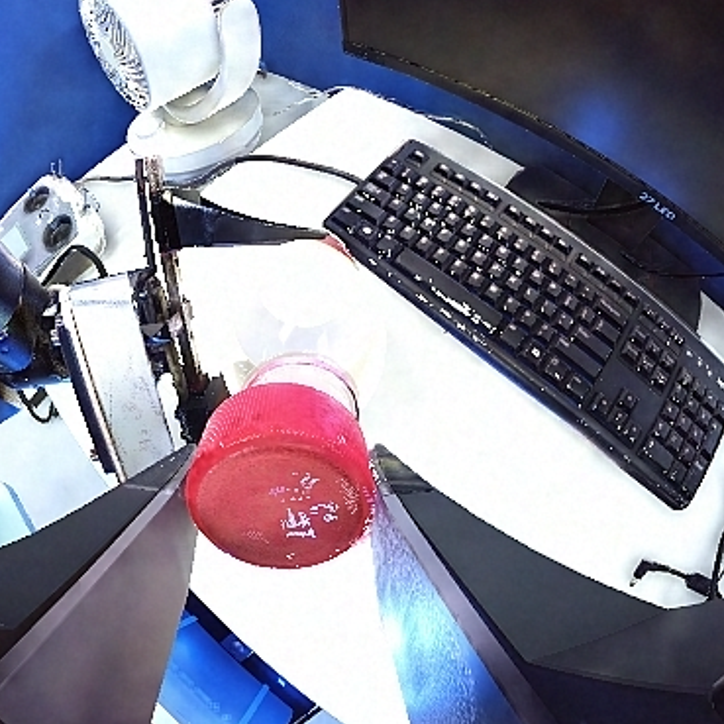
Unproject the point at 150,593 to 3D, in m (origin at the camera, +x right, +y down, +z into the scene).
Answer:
(-0.029, 0.034, 0.049)

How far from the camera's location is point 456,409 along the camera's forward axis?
13.35 inches

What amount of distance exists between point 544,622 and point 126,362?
0.125 metres

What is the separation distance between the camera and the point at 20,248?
1.327 ft

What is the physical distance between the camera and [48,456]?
1.054 meters

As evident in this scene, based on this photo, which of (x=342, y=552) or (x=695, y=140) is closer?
(x=342, y=552)

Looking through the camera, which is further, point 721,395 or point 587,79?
point 721,395

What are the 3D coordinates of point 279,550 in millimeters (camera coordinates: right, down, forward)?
(-13, 33, 67)

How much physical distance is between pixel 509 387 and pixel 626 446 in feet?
0.393

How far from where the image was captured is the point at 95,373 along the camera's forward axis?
0.111 m

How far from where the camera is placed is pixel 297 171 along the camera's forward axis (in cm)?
43.7

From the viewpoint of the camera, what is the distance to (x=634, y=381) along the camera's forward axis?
12.57 inches

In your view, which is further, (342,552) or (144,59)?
(144,59)

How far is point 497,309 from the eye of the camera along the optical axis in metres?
0.347

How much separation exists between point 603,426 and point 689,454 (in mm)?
97

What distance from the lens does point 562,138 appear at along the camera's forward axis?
0.862 feet

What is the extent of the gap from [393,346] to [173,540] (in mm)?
309
